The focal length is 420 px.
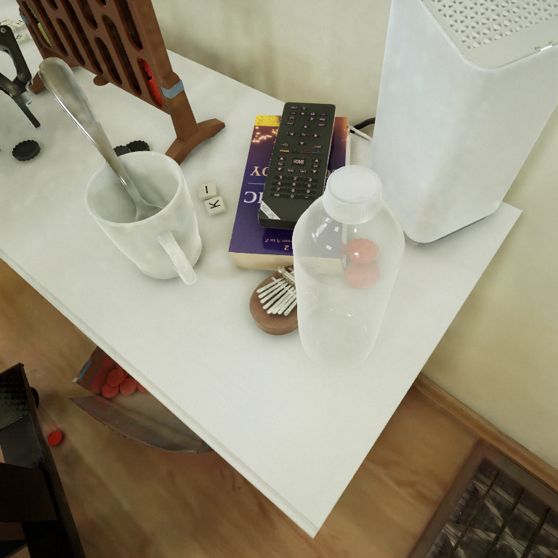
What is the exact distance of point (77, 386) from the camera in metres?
1.01

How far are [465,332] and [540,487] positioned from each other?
1.322 feet

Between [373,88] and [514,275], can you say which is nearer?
[373,88]

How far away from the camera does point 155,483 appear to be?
0.89 m

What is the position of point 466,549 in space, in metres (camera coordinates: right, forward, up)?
(0.373, 0.835, -0.538)

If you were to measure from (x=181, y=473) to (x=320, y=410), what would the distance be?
2.240 feet

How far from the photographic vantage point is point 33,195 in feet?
1.59

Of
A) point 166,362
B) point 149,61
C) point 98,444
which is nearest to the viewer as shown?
point 166,362

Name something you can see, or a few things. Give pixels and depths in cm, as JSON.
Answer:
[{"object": "clear bottle", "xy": [355, 289], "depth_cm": 22.5}, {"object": "black disc", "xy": [31, 147], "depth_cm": 51.9}, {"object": "brown game rack", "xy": [97, 38], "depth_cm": 46.0}, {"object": "grey spoon", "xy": [62, 83], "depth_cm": 32.4}]

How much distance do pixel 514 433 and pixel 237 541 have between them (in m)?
0.59

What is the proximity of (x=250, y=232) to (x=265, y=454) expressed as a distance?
0.20 m

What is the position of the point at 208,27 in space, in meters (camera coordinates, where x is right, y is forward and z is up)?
(-0.104, 0.614, 0.368)

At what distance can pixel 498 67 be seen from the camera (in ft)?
0.81

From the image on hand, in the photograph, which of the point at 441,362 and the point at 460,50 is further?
the point at 441,362

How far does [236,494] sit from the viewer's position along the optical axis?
2.860 ft

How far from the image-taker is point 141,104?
554 mm

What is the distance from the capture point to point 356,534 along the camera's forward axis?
822 millimetres

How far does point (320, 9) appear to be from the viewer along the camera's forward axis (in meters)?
0.47
